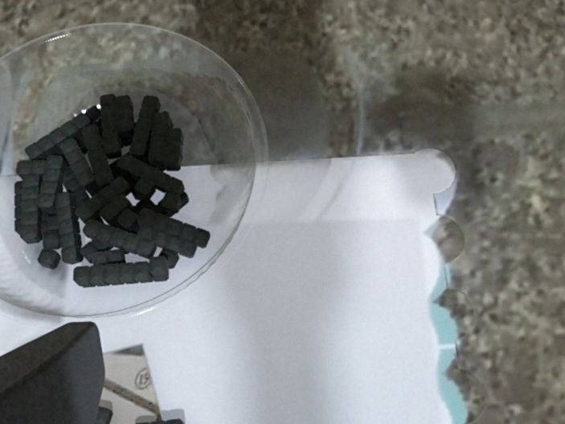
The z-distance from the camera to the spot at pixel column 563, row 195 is 375 mm.
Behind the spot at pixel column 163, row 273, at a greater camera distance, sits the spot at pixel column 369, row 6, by 81 mm.
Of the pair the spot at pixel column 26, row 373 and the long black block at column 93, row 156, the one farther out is the long black block at column 93, row 156.
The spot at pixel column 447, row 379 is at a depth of 336 mm.
